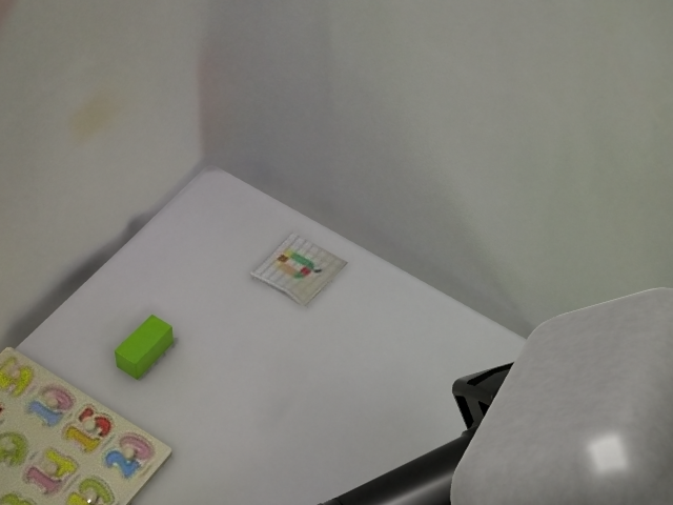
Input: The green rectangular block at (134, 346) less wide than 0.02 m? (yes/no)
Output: no
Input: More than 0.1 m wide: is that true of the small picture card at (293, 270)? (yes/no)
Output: no
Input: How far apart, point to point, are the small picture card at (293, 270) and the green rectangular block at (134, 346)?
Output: about 0.22 m
